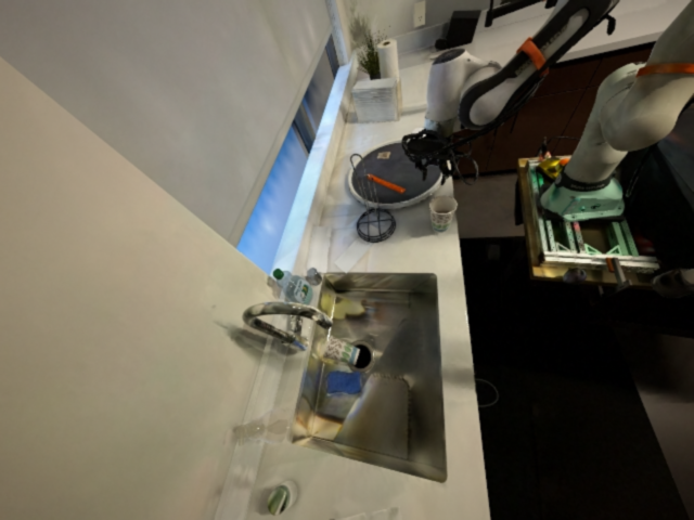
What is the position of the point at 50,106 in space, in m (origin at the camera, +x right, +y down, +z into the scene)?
(-0.400, -0.207, 0.312)

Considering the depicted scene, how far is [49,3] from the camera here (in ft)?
1.154

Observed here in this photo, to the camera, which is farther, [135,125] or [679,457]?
[679,457]

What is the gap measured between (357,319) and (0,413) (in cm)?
86.0

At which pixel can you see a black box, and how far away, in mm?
[457,34], 1522 mm

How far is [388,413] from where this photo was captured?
2.628 feet

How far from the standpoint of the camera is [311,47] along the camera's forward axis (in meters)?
1.211

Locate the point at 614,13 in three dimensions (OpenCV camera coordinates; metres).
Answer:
(1.492, -1.377, 1.291)

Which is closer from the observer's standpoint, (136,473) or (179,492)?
(136,473)

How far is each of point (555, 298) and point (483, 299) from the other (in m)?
0.399

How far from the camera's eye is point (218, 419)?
22.19 inches

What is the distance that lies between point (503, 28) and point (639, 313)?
6.121 feet

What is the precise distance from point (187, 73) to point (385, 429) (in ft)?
3.833

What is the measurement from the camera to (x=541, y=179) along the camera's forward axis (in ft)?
3.058

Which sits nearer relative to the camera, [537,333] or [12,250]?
[12,250]

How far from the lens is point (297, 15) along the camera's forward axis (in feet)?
3.521

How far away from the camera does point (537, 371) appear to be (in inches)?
50.12

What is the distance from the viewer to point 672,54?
459 mm
